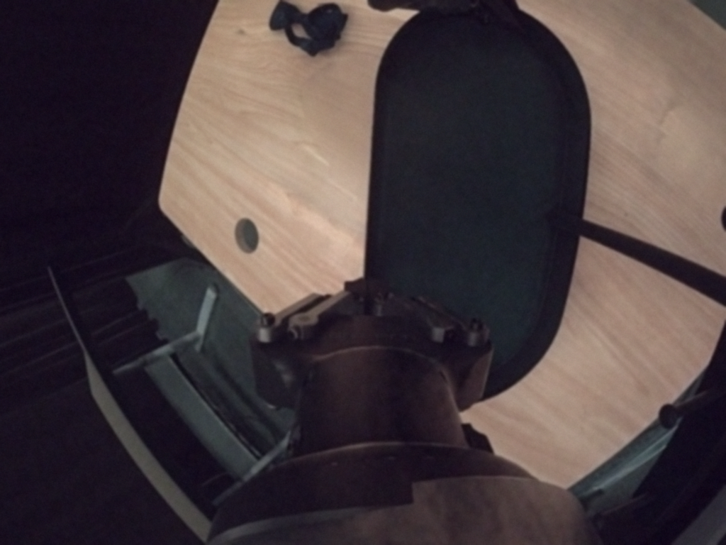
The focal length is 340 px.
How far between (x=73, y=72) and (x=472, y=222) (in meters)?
1.45

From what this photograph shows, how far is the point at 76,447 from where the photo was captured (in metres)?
1.16

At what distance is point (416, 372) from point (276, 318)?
0.06 metres

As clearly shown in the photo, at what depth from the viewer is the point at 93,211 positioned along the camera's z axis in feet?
4.17

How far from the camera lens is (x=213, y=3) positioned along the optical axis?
3.586ft

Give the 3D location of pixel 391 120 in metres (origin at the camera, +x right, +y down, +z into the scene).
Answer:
(0.019, -0.102, 0.212)

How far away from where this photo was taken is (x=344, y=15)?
305 millimetres

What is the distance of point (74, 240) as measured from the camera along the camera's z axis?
1179 mm

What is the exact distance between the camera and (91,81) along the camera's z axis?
2.826 feet

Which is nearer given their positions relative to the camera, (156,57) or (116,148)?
(156,57)

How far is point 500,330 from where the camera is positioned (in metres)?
0.26

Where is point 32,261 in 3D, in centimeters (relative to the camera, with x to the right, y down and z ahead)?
(-119.0, -4.0, 81.0)

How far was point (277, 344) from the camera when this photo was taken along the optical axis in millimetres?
117

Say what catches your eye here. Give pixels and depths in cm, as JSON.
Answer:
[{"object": "dark blue bow tie", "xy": [316, 28], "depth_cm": 30.8}]

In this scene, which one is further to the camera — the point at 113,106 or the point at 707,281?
the point at 113,106

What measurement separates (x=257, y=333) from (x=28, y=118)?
1.48m

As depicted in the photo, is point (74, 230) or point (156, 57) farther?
point (74, 230)

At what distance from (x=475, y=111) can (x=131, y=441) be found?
1.54 metres
